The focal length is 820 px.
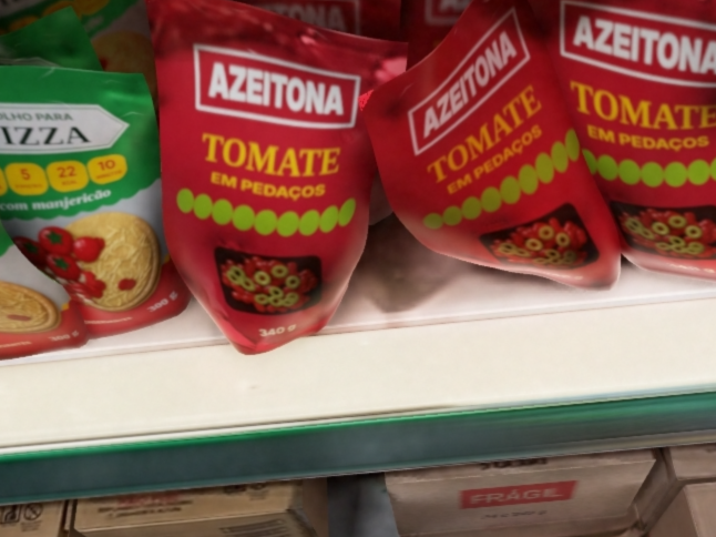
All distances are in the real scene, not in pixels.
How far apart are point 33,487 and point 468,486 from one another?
1.978 ft

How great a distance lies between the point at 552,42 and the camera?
0.358 meters

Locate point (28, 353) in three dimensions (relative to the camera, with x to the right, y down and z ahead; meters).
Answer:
(-0.179, 0.046, 0.450)

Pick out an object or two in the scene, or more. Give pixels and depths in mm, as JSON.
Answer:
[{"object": "red sauce pouch", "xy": [644, 31], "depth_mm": 331}]

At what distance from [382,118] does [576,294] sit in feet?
0.584

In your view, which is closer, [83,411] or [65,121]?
[65,121]

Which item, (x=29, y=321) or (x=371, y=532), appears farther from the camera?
(x=371, y=532)

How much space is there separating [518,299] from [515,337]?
24 mm

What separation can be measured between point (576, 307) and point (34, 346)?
0.291 meters

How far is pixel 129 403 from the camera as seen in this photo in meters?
0.435

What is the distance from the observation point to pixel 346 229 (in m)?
0.379

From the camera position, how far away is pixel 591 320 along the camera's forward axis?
0.426 m

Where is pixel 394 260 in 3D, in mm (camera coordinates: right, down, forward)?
(20, -5, 463)

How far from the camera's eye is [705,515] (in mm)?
893

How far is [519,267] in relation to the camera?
41.5 cm

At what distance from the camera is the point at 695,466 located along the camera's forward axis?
0.922 m

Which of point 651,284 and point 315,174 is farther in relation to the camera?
point 651,284

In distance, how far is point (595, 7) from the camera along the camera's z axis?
0.337 m
